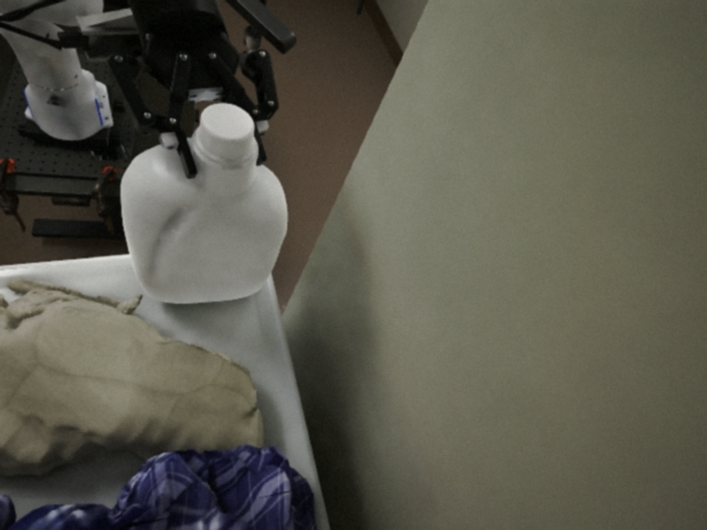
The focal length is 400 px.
How far into the scene is point (x=560, y=491), counting from the camera? Answer in a sentence.
It's 29.9 cm away.

Compute the depth of the white laundry detergent jug at (x=208, y=212) in camera coordinates. Tell me briefly.
About 38.7 cm.

Which one is more distant from the lens: point (x=473, y=392) or point (x=576, y=49)? Answer in a sentence.
Point (x=473, y=392) is further.

Which is nearer to us in this shot, point (x=608, y=50) or point (x=453, y=167)? Tell me briefly.
Should be point (x=608, y=50).

How far from the white laundry detergent jug at (x=208, y=212) is point (x=608, y=50)? Tell me briefly.
~33.6 cm

Quick one: depth of point (x=500, y=197)? Answer in a sentence.
I'd estimate 31.6 cm.

Estimate the true distance between point (x=473, y=392) and point (x=560, y=491). Tell me briefly.
Close to 10.1 cm.

Estimate the distance between the camera and point (x=577, y=354). Tell me briefly.
Depth: 27.2 cm.

